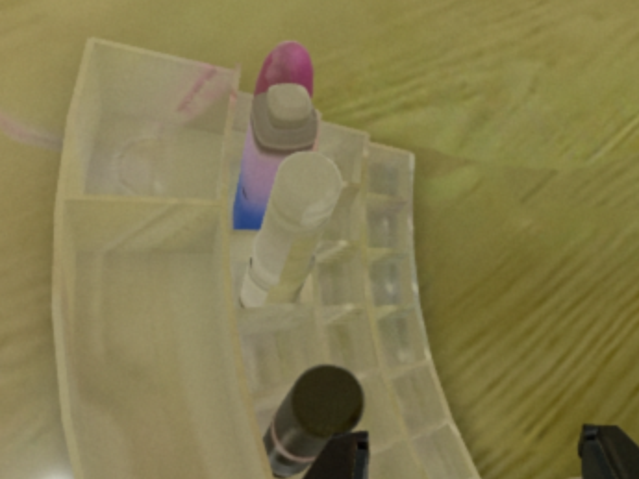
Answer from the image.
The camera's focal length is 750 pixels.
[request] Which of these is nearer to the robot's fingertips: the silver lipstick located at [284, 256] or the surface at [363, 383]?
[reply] Looks like the silver lipstick located at [284, 256].
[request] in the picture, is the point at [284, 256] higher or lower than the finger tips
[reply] The point at [284, 256] is higher in the picture.
